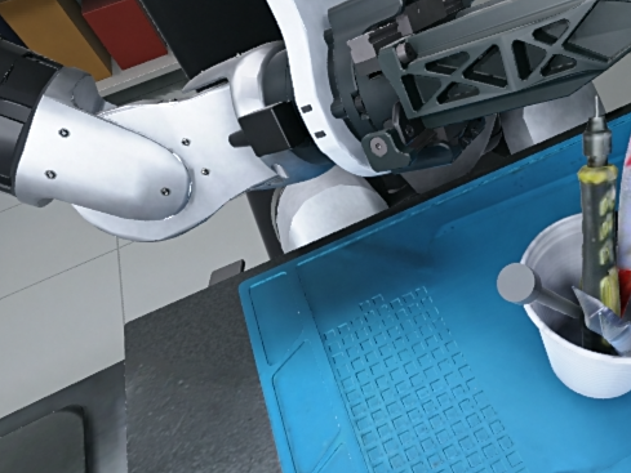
The real-world distance between pixel (521, 349) and pixel (435, 371) is approximately 45 mm.
The camera is separated from pixel (458, 402) by 213 mm.
As far as I can tell, pixel (405, 272) is 277 mm from the camera.
Measured from the camera, pixel (521, 349) is 217 mm away.
From the lens, pixel (399, 150) is about 148 mm away.
The camera sees pixel (98, 133) at a depth of 218 mm.
